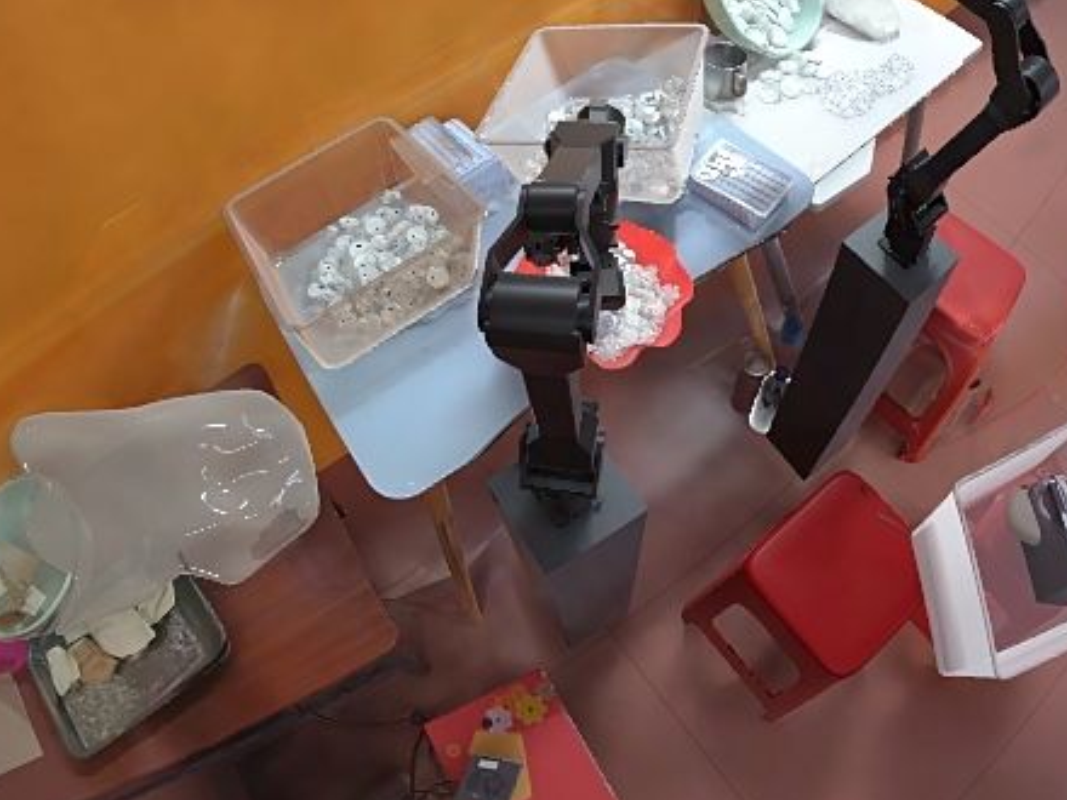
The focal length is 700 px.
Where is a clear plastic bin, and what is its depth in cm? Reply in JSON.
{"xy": [345, 221], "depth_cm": 109.3}
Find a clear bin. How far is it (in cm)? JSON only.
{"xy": [993, 575], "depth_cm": 77.2}
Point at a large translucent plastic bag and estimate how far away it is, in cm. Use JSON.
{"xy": [95, 515], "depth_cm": 95.7}
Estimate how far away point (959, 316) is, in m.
1.02
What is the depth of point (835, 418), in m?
1.12
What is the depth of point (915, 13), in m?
1.23
